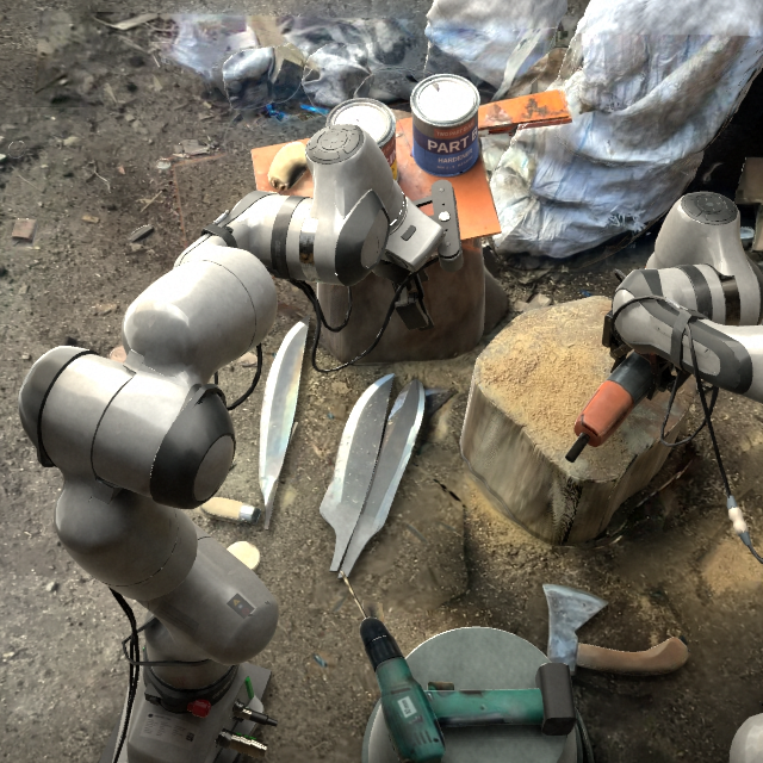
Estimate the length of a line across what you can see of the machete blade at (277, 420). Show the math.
True span ≈ 4.9 cm
Edge pixels: (261, 418), (291, 423)
Span in pixels = √((291 − 261)² + (423 − 418)²) = 30 px
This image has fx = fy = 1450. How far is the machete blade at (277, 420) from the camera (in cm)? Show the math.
Depth = focal length × true span ÷ span in pixels = 1450 × 4.9 ÷ 30 = 236.8 cm
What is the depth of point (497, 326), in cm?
235.5
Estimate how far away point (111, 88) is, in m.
2.646
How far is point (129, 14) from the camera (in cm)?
276.7
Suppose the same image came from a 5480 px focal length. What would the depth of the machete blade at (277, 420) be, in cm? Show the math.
Depth = focal length × true span ÷ span in pixels = 5480 × 4.9 ÷ 30 = 895.1 cm
